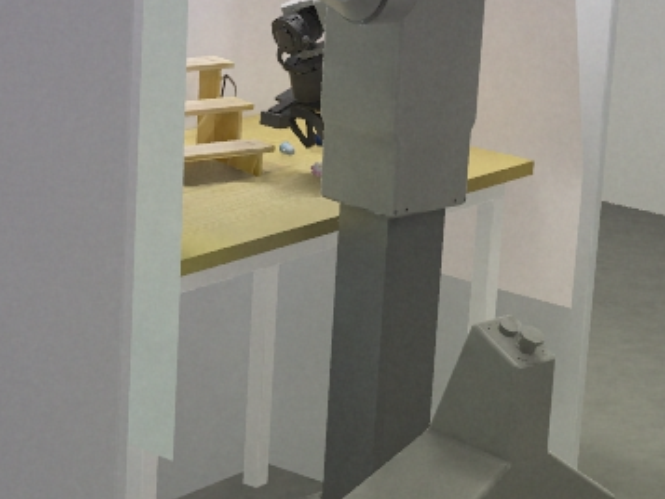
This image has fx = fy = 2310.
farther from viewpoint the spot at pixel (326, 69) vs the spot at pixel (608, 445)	spot at pixel (608, 445)
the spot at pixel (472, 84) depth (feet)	11.3
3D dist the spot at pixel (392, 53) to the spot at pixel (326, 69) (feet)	0.5
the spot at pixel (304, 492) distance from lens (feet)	14.7
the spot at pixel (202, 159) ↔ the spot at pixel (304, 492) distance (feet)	3.2
